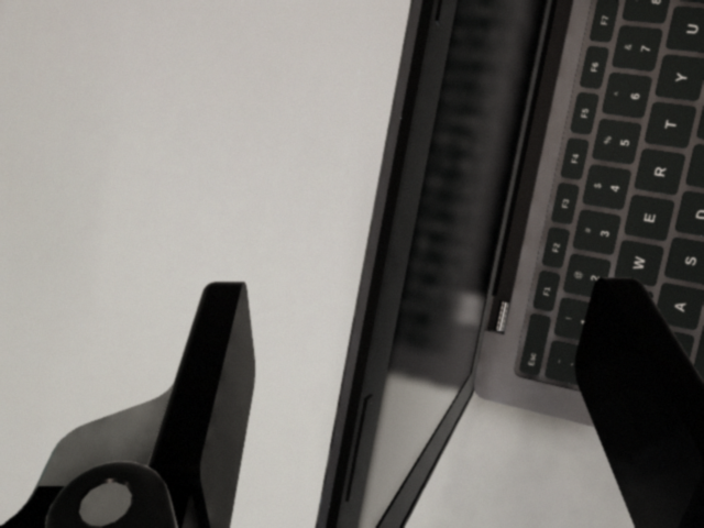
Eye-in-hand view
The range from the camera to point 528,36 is 21.7 cm.
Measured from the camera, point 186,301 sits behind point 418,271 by 21.9 cm.
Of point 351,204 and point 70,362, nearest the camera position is point 351,204.
